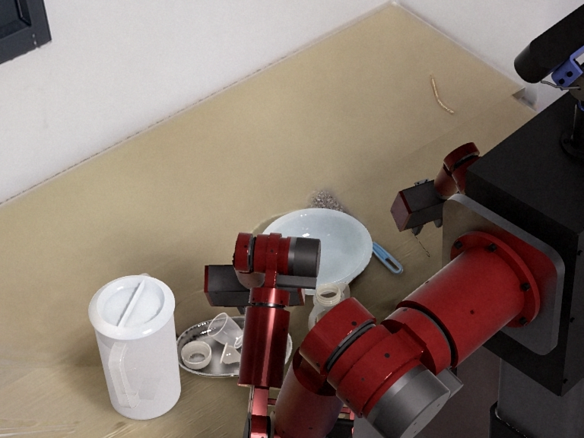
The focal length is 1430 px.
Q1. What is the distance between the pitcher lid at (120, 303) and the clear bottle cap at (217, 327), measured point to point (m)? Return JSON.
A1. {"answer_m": 0.23}

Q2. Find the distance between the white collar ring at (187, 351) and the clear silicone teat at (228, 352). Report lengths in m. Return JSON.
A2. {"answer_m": 0.08}

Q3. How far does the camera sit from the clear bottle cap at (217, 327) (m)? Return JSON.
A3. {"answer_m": 2.41}

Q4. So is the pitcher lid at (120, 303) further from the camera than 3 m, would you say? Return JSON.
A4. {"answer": false}

